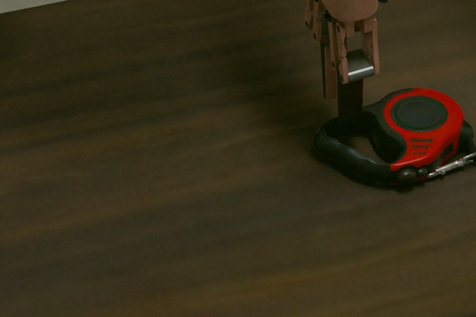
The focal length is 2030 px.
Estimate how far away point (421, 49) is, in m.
1.83
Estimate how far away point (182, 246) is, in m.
1.64
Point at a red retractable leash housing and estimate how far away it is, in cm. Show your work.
Location: (409, 143)
Opposite edges: (324, 156), (466, 120)
Apparent size = sqrt((466 - 324)^2 + (156 - 120)^2) = 146 px
True size ≈ 12.4 cm
Distance from the camera = focal length * true size / apparent size = 2030 * 12.4 / 146 = 172.4 cm
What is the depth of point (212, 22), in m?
1.86
